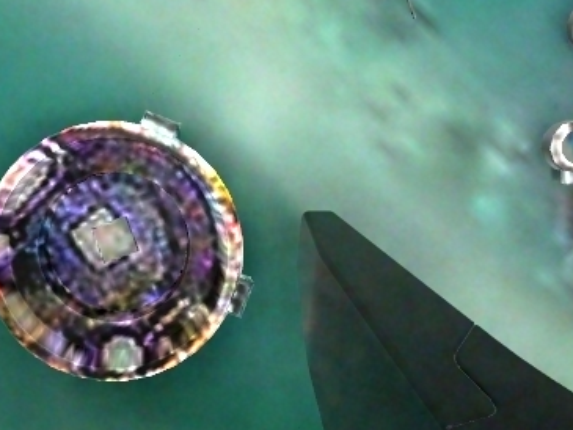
Prompt: Give the depth of the point at [127, 127] relative to the camera.
Response: 12.4 centimetres.

Prompt: So how far away from us is the point at [192, 121] in this picture?
Response: 13.7 centimetres.

Prompt: Depth to the point at [492, 400], please.
Response: 8.1 centimetres.

Prompt: How much more distant than the point at [364, 303] is the point at [200, 253]?
Response: 3.9 centimetres.

Prompt: From the camera's point of view, is the shallow round cup seen at [99, 335] more than 25 centimetres away?
Response: Nope.

Prompt: Camera distance of the point at [182, 189]?
Response: 13.3 centimetres.

Prompt: Measure the straight-line distance from the shallow round cup seen at [99, 335] to the point at [127, 127].
Response: 3.3 centimetres.

